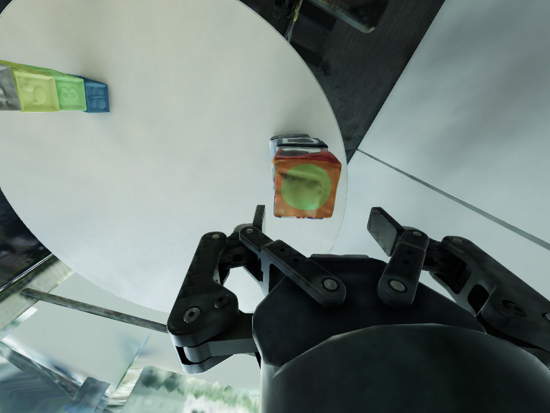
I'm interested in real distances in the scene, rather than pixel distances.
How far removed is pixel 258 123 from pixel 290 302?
0.42 m

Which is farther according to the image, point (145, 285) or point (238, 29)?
point (145, 285)

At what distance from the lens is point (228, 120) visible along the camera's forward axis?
0.43 meters

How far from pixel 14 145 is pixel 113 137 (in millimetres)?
248

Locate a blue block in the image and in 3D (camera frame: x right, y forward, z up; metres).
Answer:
[95,101], at (-0.359, 0.391, 0.210)

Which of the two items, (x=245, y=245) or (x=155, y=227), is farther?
(x=155, y=227)

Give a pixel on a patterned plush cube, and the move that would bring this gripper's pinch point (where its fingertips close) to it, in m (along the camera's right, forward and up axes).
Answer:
(291, 143), offset (-0.009, 0.126, 0.099)

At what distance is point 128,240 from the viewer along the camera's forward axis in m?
0.58

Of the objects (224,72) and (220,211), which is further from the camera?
(220,211)

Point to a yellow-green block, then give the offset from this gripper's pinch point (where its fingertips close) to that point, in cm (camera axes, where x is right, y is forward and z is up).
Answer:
(34, 83), offset (-38.9, 11.4, 18.3)

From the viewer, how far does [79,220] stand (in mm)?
555

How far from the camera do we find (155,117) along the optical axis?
1.411ft

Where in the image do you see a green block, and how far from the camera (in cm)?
(72, 99), 34.9 cm

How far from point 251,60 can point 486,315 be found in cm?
46.4

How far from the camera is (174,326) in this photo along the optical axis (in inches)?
2.52

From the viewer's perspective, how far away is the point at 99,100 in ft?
1.31

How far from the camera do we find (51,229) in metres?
0.57

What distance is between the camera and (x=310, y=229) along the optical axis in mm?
550

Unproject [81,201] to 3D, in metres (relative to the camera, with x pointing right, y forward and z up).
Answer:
(-0.522, 0.528, 0.013)

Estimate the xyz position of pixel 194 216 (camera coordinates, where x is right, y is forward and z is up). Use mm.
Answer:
(-222, 539, -27)

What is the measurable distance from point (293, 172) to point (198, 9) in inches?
14.51
